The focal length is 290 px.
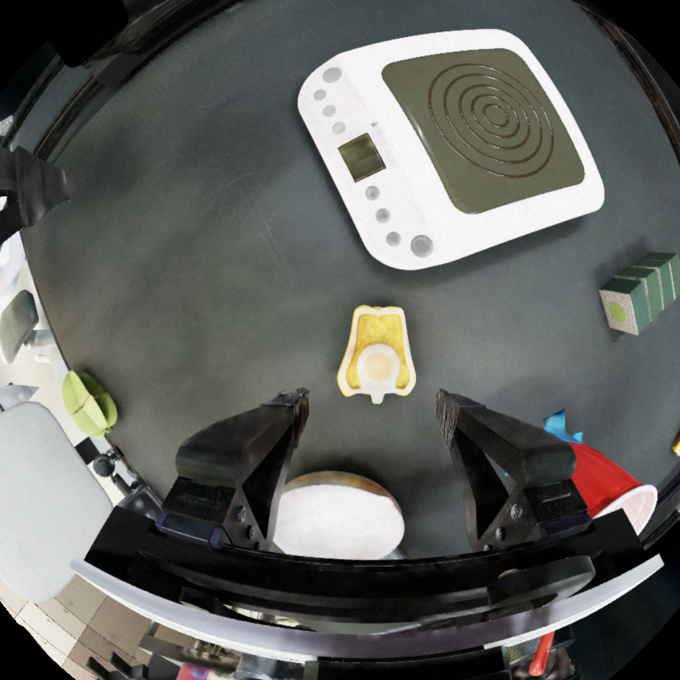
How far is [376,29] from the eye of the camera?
13.9cm

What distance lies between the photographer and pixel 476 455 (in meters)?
0.107

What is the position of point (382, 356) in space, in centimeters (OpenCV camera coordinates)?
(2.6, 1.0, 17.6)

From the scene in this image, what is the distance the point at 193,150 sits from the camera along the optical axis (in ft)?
0.569

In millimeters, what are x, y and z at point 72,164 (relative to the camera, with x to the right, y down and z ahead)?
(-282, -188, 176)

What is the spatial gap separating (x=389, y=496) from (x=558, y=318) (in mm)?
191

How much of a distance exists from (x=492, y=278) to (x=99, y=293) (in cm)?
32.8

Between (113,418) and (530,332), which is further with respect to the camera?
(113,418)

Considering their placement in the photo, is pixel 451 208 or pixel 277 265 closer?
pixel 451 208

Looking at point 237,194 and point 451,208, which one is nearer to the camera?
point 451,208

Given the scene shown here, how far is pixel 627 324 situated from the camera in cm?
15.2

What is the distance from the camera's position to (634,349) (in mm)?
180

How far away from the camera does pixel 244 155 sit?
174 millimetres

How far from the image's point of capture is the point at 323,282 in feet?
0.627

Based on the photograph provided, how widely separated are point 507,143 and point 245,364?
0.233m

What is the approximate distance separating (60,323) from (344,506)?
351 millimetres

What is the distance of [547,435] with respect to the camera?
0.240 ft
